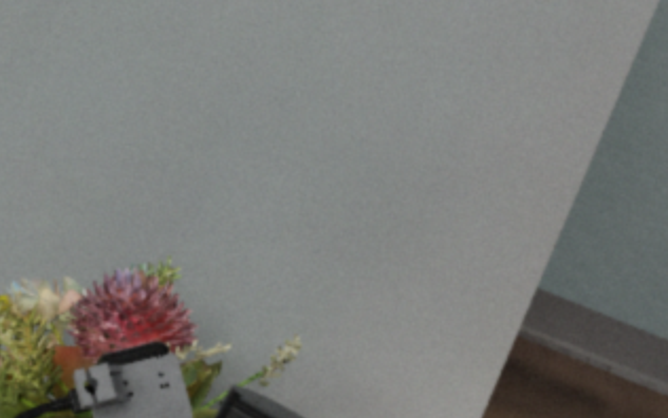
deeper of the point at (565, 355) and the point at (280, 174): point at (565, 355)
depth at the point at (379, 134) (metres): 1.3
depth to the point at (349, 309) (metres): 1.2
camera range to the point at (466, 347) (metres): 1.2
